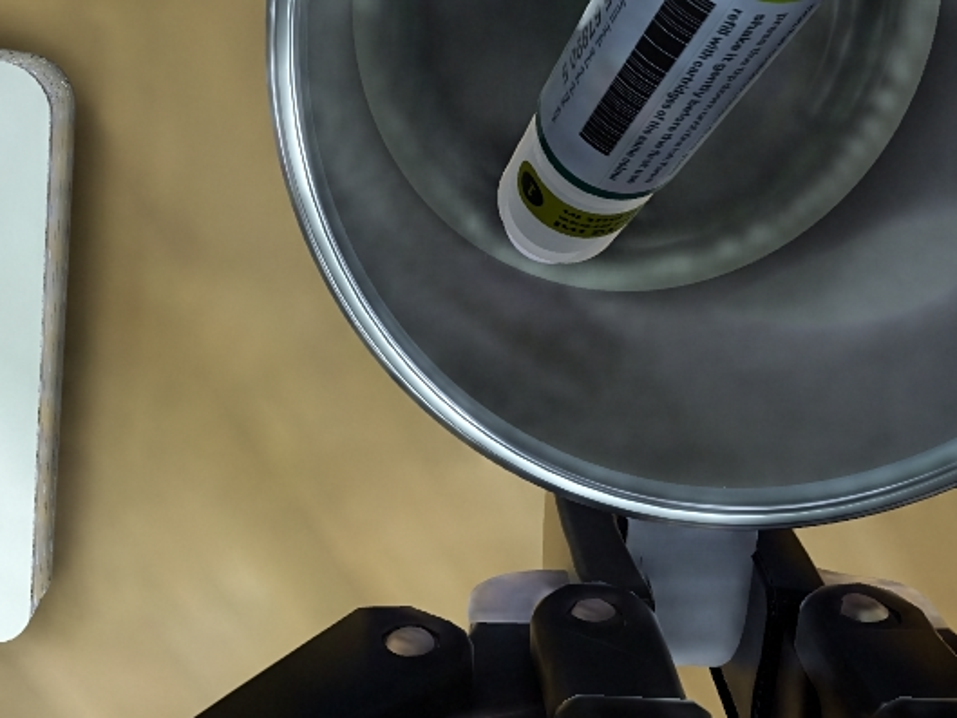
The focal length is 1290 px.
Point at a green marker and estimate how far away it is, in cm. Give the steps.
Location: (646, 107)
Opposite edges: (569, 39), (698, 148)
Span in the image = sqrt((698 - 569)**2 + (148 - 39)**2) = 169 px
Physical span ~ 2.0 cm
Distance = focal length * physical span / span in the image = 1290 * 2.0 / 169 = 15.3 cm
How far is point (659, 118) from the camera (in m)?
0.145
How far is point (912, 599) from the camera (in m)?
0.135
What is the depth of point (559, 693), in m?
0.109
